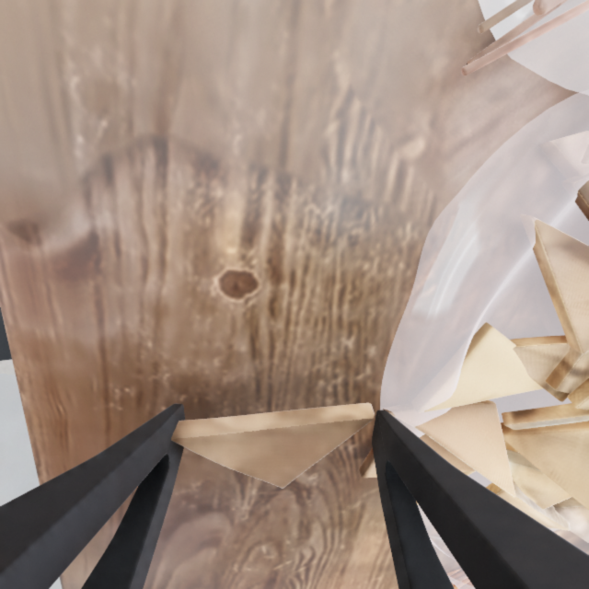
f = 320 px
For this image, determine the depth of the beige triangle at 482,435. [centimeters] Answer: The beige triangle at 482,435 sits about 14.2 centimeters away.
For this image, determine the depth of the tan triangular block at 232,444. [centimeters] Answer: The tan triangular block at 232,444 sits about 9.6 centimeters away.
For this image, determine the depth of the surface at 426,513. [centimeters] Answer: The surface at 426,513 sits about 6.7 centimeters away.
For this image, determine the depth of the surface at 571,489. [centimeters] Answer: The surface at 571,489 sits about 12.5 centimeters away.
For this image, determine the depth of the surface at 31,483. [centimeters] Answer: The surface at 31,483 sits about 67.4 centimeters away.
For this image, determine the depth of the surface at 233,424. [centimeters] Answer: The surface at 233,424 sits about 9.8 centimeters away.
